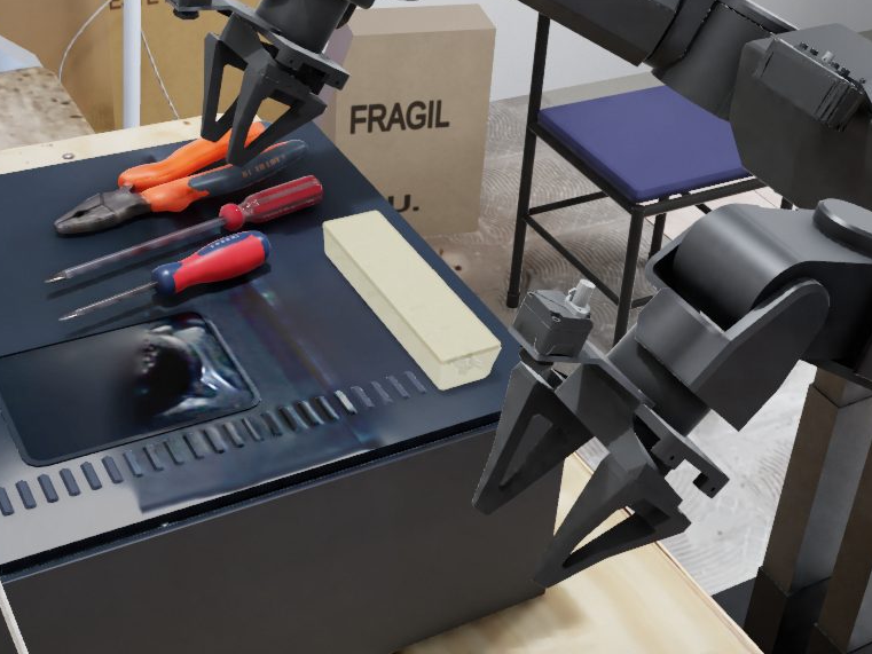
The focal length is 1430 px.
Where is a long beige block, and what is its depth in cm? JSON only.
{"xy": [379, 277], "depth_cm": 99.0}
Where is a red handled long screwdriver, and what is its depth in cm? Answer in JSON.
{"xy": [233, 217], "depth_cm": 105.6}
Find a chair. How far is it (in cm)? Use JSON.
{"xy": [630, 155], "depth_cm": 264.5}
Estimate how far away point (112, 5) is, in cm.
280.0
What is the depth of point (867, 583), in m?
1.46
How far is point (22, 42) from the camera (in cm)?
274.4
